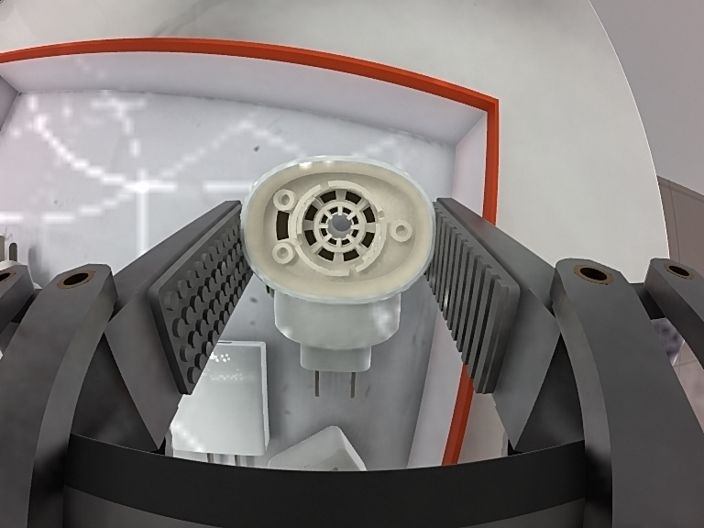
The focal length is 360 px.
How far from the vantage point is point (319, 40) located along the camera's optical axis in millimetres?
184

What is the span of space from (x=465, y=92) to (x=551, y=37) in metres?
0.174

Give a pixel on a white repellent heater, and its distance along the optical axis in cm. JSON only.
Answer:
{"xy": [323, 312], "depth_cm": 9.7}

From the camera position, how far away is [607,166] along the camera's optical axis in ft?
0.662

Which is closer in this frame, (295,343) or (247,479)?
(247,479)

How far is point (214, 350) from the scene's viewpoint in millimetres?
132

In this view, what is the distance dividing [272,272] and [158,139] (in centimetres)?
12.7

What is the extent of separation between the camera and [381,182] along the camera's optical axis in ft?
0.329

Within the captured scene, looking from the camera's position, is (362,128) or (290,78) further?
(362,128)

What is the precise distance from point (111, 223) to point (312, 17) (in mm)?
170

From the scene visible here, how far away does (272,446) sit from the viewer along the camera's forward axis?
0.151 m

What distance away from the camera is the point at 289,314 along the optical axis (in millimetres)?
101

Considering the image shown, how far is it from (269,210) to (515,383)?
3.16 inches

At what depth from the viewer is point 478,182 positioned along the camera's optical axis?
14.6 cm

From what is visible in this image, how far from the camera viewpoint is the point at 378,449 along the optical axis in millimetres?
157

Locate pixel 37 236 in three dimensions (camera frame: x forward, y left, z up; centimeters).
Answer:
(14.6, 18.0, 1.5)

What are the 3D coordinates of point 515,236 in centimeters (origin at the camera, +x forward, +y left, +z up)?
(18.3, -9.1, 1.6)

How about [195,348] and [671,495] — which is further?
[195,348]
